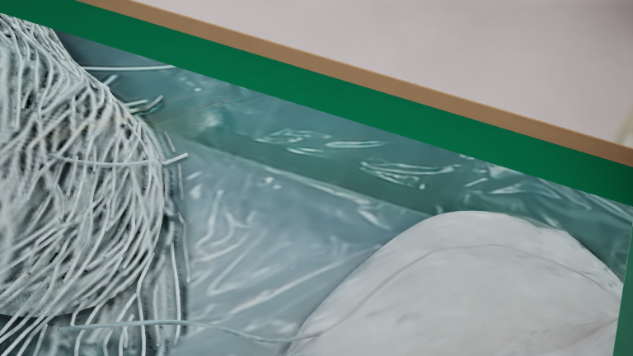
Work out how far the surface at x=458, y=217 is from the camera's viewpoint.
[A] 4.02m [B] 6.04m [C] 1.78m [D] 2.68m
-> [C] 1.78m
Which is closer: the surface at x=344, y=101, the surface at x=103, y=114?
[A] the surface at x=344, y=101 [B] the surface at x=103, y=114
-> [A] the surface at x=344, y=101
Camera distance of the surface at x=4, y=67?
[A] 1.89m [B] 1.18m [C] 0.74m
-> [A] 1.89m
